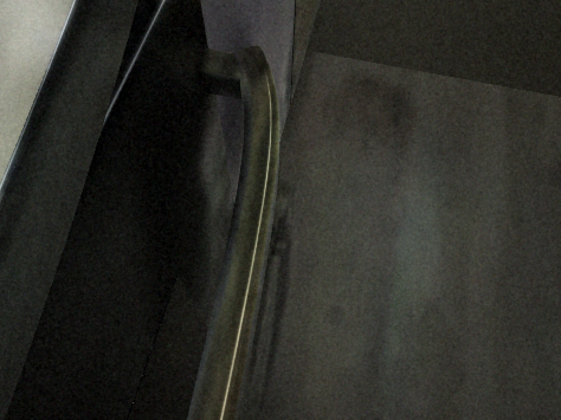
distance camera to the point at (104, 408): 232 mm
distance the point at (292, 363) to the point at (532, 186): 686 mm
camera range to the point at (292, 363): 922 mm
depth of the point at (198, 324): 399 mm
